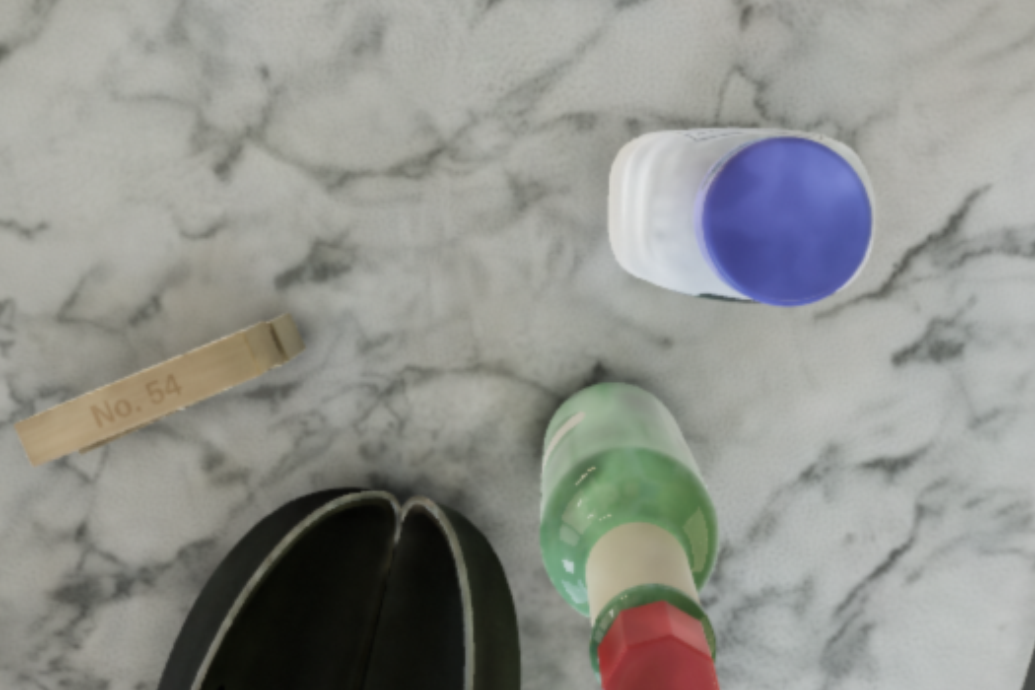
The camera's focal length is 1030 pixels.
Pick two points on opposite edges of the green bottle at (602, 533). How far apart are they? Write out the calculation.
Actual size ≈ 4.7 cm
Endpoints: (540, 546), (715, 510)
Size in pixels = √((715 − 540)² + (546 − 510)²) = 179 px
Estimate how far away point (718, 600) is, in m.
0.373
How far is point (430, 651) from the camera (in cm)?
36.6
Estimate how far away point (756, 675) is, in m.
0.375
